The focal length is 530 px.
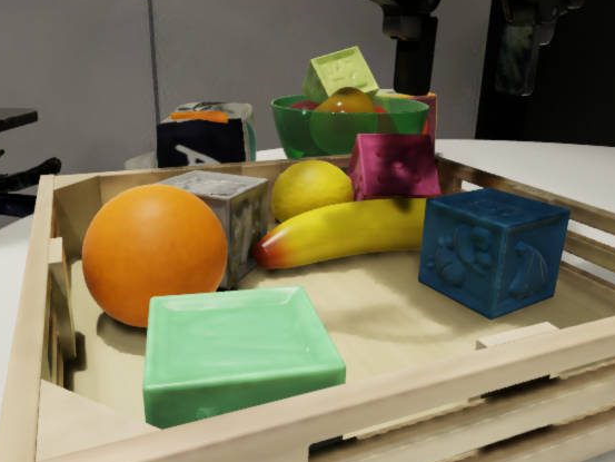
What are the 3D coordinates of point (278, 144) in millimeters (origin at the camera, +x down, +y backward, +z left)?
(-265, -1600, 89)

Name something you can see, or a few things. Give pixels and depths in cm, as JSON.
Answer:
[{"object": "blue block", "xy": [502, 229], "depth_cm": 26.4}, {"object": "orange fruit", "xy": [188, 234], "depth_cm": 24.0}, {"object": "yellow banana", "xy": [406, 228], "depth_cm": 34.8}]

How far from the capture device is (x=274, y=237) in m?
0.32

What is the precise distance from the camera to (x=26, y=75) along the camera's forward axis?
1422mm

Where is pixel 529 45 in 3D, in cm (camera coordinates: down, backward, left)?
(-10.1, -28.9, -12.1)

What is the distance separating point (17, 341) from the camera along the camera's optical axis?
0.16m

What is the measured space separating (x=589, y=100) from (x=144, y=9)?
47.70 inches

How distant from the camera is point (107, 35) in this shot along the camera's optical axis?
1.42 metres

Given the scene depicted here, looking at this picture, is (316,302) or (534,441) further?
(316,302)

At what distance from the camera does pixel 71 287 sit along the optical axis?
302 millimetres

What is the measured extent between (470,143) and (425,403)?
696mm

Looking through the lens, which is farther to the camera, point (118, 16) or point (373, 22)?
point (373, 22)

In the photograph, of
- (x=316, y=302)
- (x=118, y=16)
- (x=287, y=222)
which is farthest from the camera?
(x=118, y=16)

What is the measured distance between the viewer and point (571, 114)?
146.5cm

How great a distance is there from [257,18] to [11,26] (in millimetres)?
659

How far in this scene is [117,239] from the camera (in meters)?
0.23

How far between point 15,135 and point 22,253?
4.300ft

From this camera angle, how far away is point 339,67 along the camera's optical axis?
0.53 m
